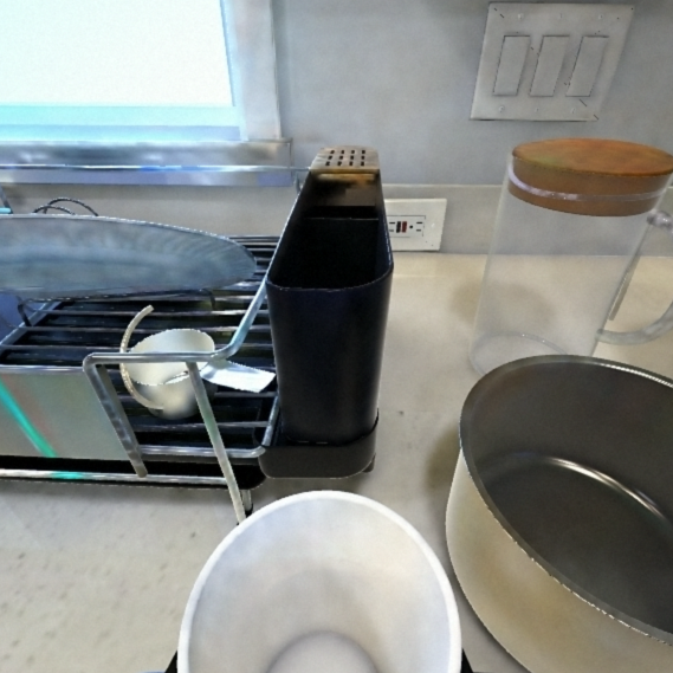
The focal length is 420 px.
Weighing the glass pitcher at [535, 269] against the plate at [79, 246] for camera distance, the nearer is the plate.
Measured in 3D, the distance from the glass pitcher at [535, 269] to the plate at [79, 246] is 310 mm.
From the viewpoint of this photo, the surface at [394, 384] is 414 mm away.
The picture puts the surface at [188, 149] at a depth of 562 mm.
Comparing how far the surface at [485, 162] and the surface at [383, 602] are from the camera, the farther is the surface at [485, 162].
